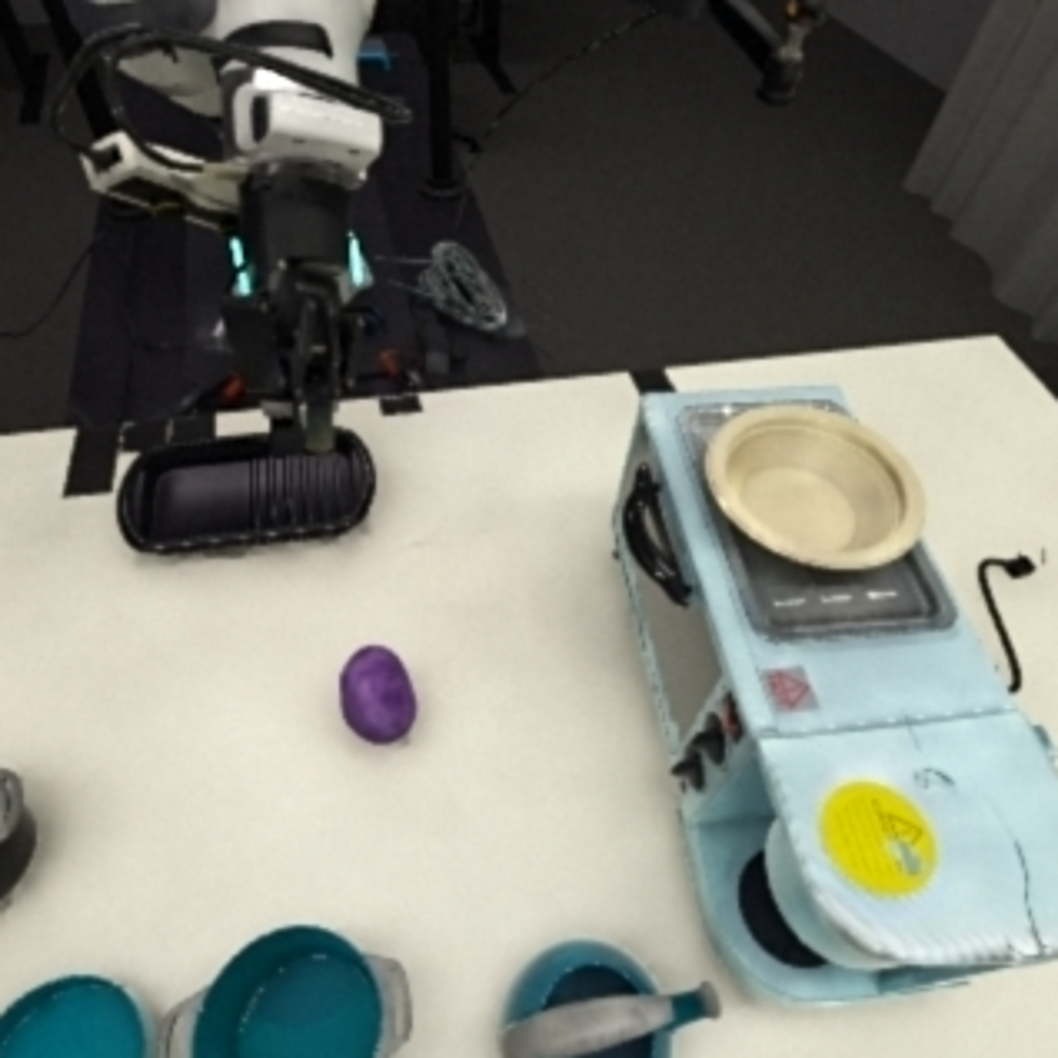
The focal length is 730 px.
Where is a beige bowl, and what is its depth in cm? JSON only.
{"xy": [820, 497], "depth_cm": 56.8}
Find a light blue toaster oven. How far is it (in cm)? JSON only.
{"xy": [923, 766], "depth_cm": 43.2}
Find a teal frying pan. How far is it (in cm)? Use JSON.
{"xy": [68, 1056], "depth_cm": 49.3}
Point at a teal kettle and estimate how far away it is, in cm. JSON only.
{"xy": [567, 1049], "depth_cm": 41.0}
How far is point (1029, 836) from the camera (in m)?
0.412
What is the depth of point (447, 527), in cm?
78.0
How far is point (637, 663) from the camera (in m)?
0.699
